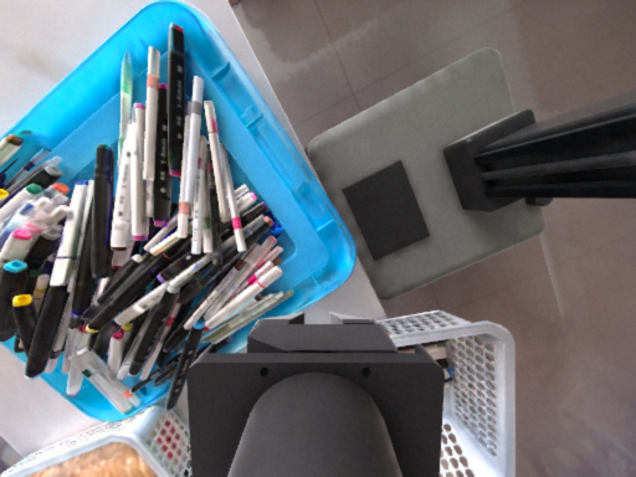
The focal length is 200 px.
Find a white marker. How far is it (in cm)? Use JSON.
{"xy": [215, 142], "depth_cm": 22.9}
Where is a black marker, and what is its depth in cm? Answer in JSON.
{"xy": [175, 78], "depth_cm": 21.3}
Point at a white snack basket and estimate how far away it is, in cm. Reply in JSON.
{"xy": [140, 425], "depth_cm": 27.8}
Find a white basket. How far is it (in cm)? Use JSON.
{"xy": [506, 365], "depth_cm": 22.6}
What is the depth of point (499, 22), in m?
0.572
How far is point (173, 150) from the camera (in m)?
0.222
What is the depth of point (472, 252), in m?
0.512
